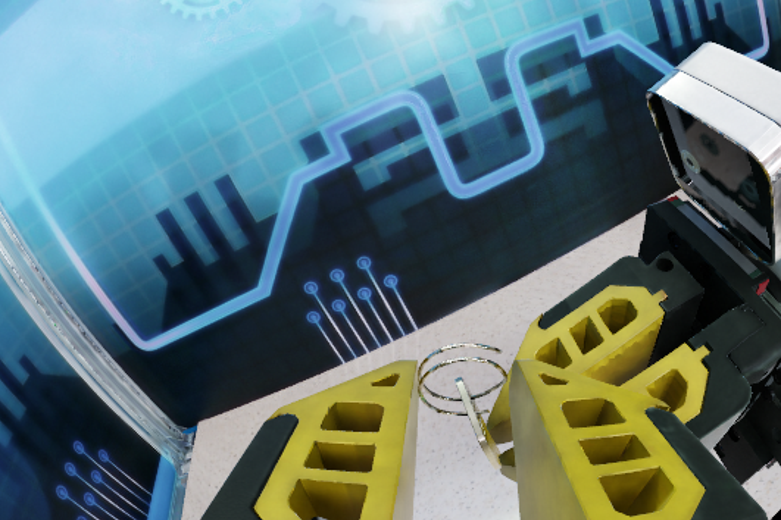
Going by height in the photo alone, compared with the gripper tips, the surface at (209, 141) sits higher.
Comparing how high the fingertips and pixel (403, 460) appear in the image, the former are higher.
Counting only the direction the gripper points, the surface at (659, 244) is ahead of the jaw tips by 1.8 inches.
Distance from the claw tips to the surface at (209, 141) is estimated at 17.2 inches.
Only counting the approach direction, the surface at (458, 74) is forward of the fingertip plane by 16.8 inches.
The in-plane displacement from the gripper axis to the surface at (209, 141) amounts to 9.8 inches left and 2.3 inches down.
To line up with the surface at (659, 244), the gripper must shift right.
